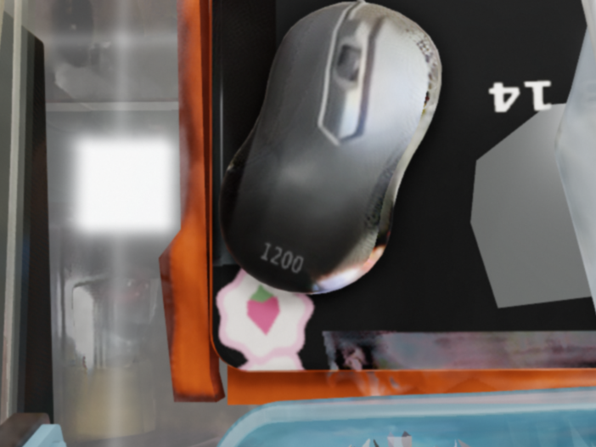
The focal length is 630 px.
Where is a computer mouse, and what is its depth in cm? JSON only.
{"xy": [335, 201], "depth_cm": 24.5}
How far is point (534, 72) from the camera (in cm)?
27.0
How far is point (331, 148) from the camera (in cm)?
24.4
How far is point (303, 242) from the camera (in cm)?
24.5
